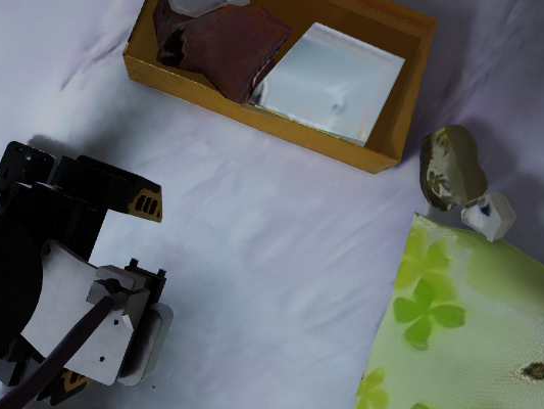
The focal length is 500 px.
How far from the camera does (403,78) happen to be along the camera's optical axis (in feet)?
2.189

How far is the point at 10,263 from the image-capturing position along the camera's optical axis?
0.620 ft

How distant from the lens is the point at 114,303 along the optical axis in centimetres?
23.5

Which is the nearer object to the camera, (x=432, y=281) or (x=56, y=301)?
(x=56, y=301)

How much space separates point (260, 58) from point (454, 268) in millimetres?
340

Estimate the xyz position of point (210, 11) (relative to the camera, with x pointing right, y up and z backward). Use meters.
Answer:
(-0.077, 0.242, -0.634)

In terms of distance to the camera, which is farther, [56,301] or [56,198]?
[56,198]

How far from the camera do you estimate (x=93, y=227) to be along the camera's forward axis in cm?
29.2

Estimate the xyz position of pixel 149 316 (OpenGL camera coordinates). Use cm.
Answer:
(-6.4, -5.9, -26.5)

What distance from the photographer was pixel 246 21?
0.622 metres

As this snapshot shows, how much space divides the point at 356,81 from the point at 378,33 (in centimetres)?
10.0

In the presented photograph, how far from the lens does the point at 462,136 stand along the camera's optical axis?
2.041 ft

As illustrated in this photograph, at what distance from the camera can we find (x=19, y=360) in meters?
0.284

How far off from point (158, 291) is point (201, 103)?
17.39 inches

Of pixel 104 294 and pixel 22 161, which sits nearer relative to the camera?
pixel 104 294

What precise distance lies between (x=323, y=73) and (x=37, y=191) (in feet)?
1.354

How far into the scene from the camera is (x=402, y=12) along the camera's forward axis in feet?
2.077
